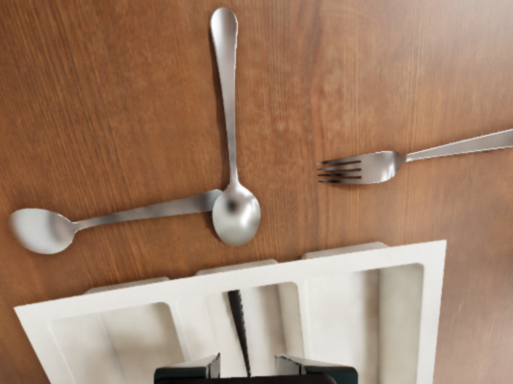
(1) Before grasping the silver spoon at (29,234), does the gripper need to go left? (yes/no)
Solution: yes
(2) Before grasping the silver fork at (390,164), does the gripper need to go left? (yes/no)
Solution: no
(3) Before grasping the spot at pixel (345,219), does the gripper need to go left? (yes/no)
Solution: no
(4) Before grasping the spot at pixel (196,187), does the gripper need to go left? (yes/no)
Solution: yes
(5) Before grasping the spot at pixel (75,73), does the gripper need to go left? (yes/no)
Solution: yes
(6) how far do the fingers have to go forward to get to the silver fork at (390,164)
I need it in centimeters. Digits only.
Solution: 5.1
